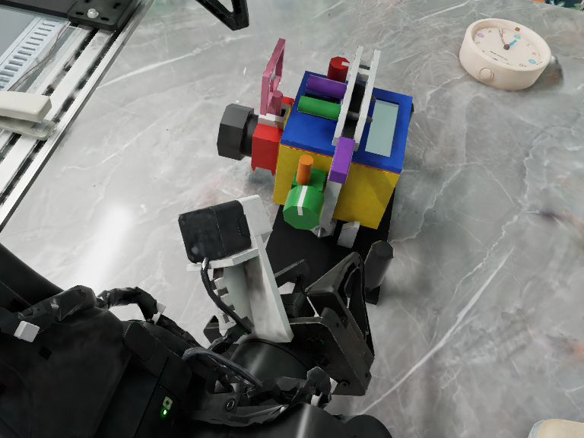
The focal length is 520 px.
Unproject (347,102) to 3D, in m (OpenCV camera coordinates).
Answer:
(0.046, -0.097, 0.431)

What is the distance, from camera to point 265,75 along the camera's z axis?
1.436 ft

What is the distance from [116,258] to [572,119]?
632mm

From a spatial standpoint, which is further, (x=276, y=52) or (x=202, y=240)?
(x=276, y=52)

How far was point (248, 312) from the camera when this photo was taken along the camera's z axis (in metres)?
0.316

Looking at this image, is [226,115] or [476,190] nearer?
[226,115]

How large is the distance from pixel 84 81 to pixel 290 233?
0.351 metres

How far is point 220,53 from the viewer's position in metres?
0.726

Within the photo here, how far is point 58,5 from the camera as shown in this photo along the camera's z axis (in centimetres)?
72.3

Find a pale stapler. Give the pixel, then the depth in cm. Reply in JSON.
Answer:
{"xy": [30, 123], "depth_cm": 59.0}

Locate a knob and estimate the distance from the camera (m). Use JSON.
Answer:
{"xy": [307, 209], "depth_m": 0.445}

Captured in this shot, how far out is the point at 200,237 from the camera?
0.300m

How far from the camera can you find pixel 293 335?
31.3 cm

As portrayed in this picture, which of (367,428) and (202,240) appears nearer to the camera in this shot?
(367,428)

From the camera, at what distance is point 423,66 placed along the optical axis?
2.500 feet

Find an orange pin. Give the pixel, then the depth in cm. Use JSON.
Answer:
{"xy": [301, 171], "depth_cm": 45.1}

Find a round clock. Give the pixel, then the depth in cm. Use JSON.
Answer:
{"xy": [481, 55], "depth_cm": 72.9}

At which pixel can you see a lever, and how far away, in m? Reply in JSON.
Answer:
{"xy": [336, 167], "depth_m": 0.398}

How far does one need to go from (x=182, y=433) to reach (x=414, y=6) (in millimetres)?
799

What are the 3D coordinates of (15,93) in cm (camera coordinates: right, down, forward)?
(-30.3, -13.8, 56.9)

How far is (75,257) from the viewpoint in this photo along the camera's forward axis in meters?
0.509

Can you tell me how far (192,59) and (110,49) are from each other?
4.31 inches
